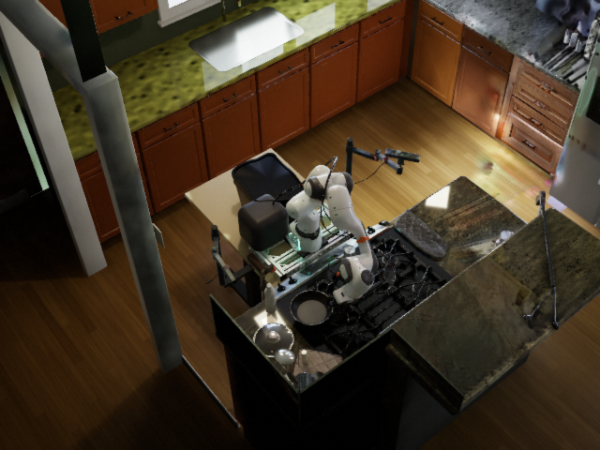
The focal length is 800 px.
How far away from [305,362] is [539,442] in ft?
5.19

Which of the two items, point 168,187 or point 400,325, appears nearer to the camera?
point 400,325

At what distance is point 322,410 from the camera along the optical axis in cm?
348.9

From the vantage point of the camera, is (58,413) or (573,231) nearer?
(573,231)

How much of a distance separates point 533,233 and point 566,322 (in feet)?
3.94

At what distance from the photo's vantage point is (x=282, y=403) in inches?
136.65

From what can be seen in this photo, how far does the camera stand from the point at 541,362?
4.70 metres

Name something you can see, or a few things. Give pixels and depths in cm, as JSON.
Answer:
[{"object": "ladle", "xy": [289, 359], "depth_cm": 333.3}, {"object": "grate", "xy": [365, 307], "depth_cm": 382.8}, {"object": "pan", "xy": [303, 309], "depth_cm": 379.0}, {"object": "gray quilted oven mitt", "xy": [414, 235], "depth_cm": 412.9}]

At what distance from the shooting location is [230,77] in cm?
506.2

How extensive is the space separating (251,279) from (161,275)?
0.69 metres

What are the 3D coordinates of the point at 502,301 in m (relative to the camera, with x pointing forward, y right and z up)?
(3.662, 0.933, -0.351)

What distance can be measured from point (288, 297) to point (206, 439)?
107.1 cm

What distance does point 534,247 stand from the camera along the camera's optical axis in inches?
152.49

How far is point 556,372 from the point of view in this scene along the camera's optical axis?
4650mm

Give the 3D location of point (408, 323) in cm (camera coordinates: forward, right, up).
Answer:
(358.9, 48.8, -44.6)

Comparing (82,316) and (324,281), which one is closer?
(324,281)

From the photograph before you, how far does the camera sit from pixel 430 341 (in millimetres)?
3524

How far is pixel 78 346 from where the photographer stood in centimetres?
482.6
